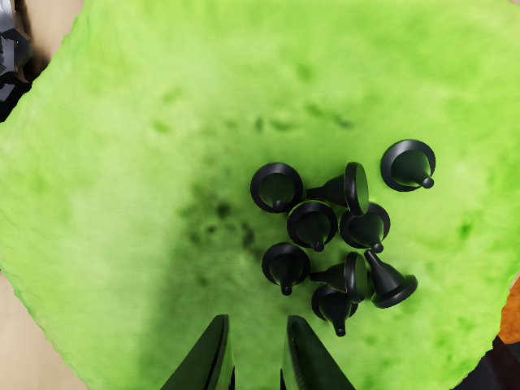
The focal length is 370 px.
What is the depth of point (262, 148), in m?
0.11
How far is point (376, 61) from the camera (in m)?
0.10
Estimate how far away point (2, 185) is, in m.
0.12
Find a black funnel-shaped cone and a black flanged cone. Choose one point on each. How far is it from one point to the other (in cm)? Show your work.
Black funnel-shaped cone: at (292, 266), depth ≈ 11.4 cm
Black flanged cone: at (405, 168), depth ≈ 10.2 cm
Difference in the image plane ≈ 4.2 cm
Depth difference = 11.4 - 10.2 = 1.2 cm
Straight-line distance = √(difference in the image plane² + depth difference²) = √(4.2² + 1.2²) = 4.4 cm
